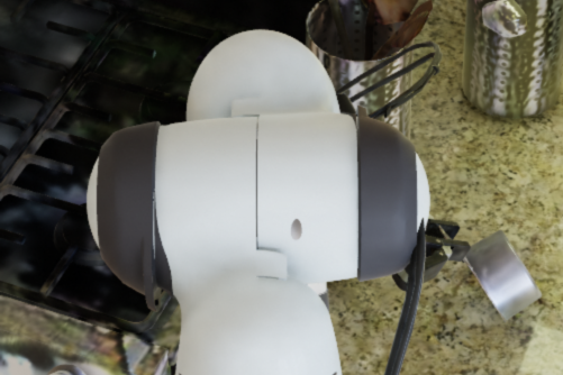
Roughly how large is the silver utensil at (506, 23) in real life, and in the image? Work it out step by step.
Real span ≈ 4.2 cm
Edge pixels: (494, 1), (514, 36)
Span in pixels = √((514 − 494)² + (36 − 1)²) = 40 px
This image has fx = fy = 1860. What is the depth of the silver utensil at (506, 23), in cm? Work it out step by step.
Depth = focal length × real span ÷ span in pixels = 1860 × 4.2 ÷ 40 = 195.3 cm
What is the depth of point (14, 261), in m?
1.95
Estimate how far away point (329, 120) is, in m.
1.20
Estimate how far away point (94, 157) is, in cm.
206.3
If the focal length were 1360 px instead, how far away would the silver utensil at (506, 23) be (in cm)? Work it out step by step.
Depth = focal length × real span ÷ span in pixels = 1360 × 4.2 ÷ 40 = 142.8 cm
